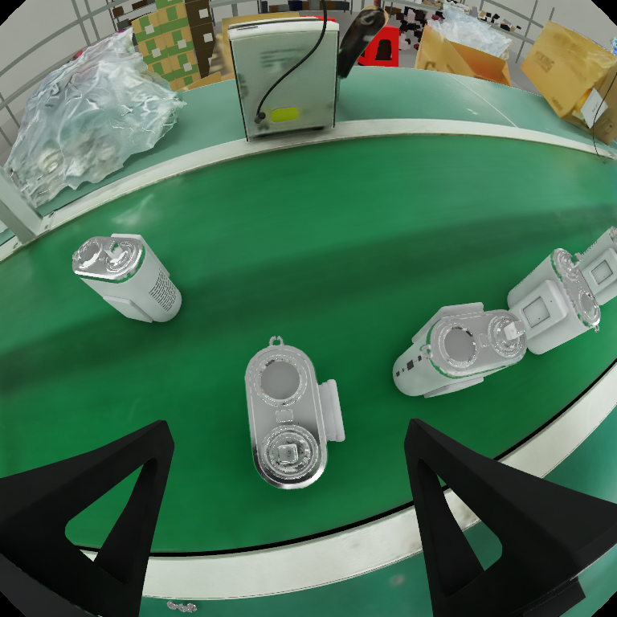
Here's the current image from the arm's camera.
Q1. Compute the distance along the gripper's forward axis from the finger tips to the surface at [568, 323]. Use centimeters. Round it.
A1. About 8 cm.

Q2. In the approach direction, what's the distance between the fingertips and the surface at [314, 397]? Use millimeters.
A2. The surface at [314, 397] is 40 mm ahead.

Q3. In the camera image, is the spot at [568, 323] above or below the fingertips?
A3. The spot at [568, 323] appears above the fingertips in the camera image.

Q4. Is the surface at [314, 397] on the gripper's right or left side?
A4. Right, no doubt.

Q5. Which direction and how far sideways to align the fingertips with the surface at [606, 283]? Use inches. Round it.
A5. 14 in to the right.

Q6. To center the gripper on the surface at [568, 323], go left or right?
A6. Right, no doubt.

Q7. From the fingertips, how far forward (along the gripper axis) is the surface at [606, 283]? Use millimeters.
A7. 137 mm along the approach axis.

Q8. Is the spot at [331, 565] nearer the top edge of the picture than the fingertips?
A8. No.

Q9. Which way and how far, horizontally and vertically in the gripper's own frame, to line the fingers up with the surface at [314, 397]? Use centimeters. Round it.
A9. Shift 1 cm to the right and 1 cm down.

